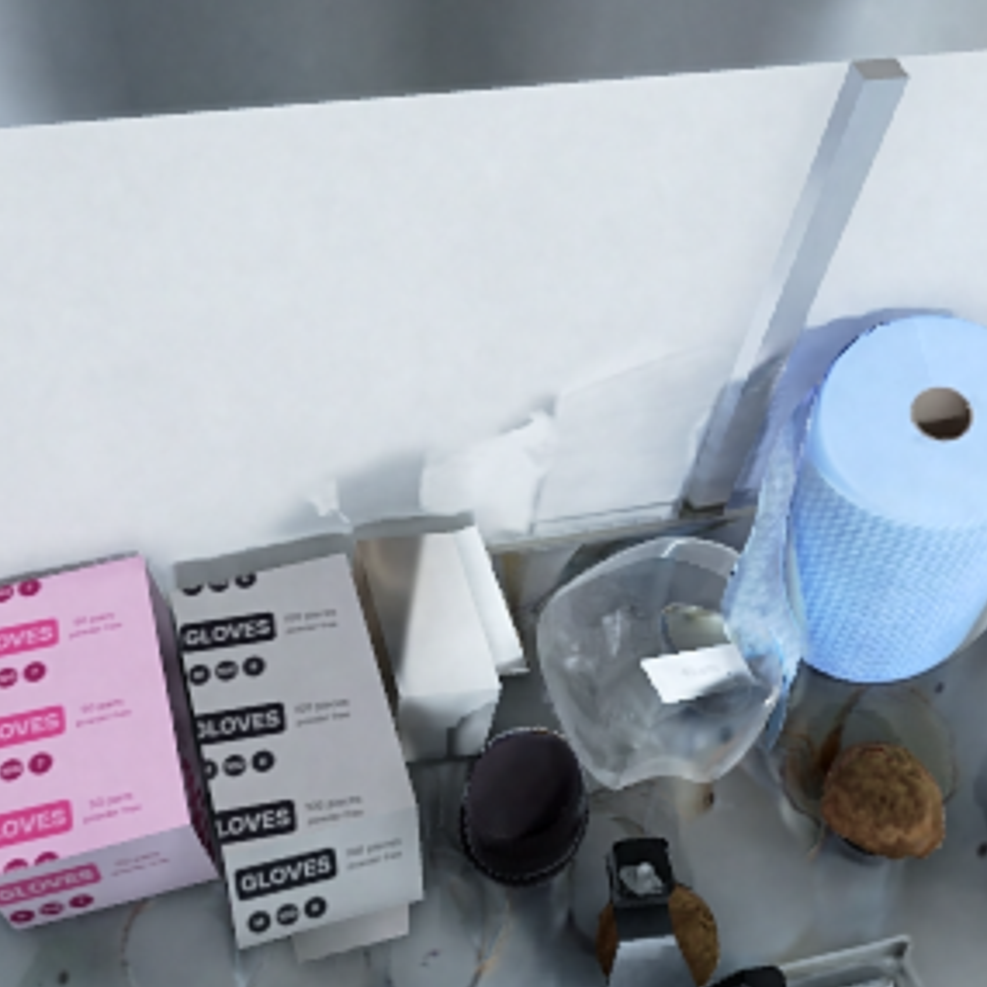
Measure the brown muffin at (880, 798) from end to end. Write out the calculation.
Real size: about 7.5 cm
Edge pixels: (820, 798), (941, 798)
Size in the image = 941 - 820 = 121 px
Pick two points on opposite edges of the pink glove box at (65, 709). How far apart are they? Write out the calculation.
Real size: about 21.0 cm
Edge pixels: (40, 578), (103, 906)
Size in the image = sqrt((103 - 40)^2 + (906 - 578)^2) = 334 px
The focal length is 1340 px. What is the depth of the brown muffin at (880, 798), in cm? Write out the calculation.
Distance = focal length * real size / size in the image = 1340 * 7.5 / 121 = 83.1 cm
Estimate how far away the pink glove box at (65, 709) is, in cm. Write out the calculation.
Distance = focal length * real size / size in the image = 1340 * 21.0 / 334 = 84.3 cm
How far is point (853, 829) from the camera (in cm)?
82.7
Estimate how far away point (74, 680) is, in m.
0.816
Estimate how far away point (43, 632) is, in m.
0.835
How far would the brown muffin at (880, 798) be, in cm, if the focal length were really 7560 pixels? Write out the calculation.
Distance = focal length * real size / size in the image = 7560 * 7.5 / 121 = 468.6 cm
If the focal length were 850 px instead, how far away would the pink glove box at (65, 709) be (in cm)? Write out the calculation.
Distance = focal length * real size / size in the image = 850 * 21.0 / 334 = 53.4 cm
